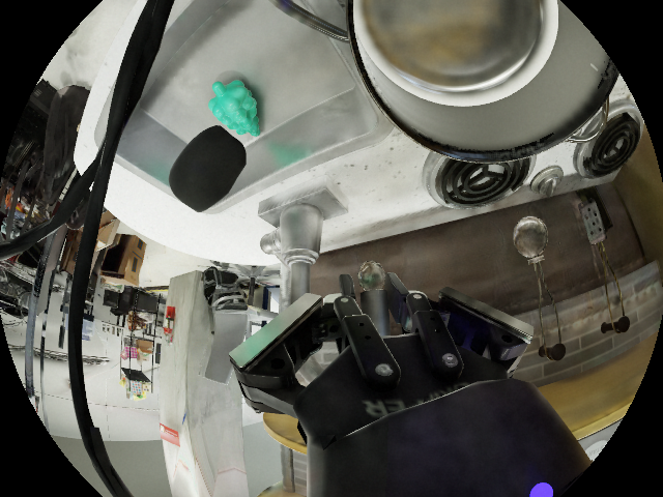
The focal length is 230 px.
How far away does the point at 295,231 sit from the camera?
8.61 inches

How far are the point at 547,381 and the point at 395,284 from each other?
230 millimetres

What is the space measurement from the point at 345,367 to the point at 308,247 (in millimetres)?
148

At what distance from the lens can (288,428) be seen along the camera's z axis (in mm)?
166

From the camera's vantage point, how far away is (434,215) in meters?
0.286

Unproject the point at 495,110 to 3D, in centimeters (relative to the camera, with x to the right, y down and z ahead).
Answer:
(9.9, -8.3, 9.8)

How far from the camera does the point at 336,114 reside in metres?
0.193

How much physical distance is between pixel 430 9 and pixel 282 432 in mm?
308

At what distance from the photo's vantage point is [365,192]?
24.4 centimetres

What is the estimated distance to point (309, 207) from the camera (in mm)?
229

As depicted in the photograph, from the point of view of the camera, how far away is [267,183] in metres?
0.224

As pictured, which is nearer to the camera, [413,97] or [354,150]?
[413,97]

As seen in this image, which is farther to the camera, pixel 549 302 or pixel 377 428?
pixel 549 302

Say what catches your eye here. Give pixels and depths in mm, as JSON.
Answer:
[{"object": "hanging ladle", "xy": [531, 239], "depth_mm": 187}, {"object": "green toy", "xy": [242, 112], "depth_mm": 175}, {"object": "grey panel", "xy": [222, 326], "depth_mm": 1669}, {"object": "tap lever", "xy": [265, 240], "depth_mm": 251}, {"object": "hanging utensil", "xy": [593, 237], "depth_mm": 139}, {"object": "open carton", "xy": [123, 274], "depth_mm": 1295}]

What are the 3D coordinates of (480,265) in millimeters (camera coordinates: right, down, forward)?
(191, 22, 257)

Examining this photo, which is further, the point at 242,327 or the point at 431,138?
the point at 242,327

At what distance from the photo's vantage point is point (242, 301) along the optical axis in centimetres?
167.0

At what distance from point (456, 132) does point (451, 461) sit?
13.2 cm
